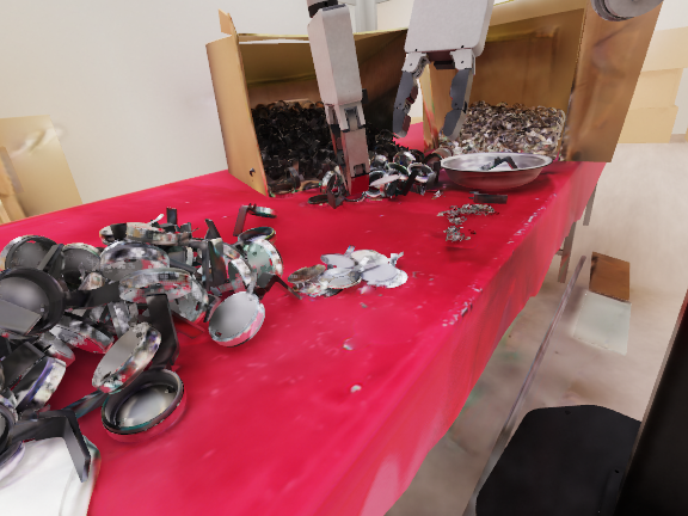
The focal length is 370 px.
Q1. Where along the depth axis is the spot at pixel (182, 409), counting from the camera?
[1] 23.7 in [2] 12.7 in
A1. 2

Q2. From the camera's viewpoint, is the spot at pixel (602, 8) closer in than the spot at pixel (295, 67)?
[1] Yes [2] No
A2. 1

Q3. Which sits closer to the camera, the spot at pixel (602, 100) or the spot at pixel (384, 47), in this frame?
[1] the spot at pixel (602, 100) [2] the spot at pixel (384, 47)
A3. 1

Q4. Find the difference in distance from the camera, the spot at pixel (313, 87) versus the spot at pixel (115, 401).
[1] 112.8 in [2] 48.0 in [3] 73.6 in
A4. 2

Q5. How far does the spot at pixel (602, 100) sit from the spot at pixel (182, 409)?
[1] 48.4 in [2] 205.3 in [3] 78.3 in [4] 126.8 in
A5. 1

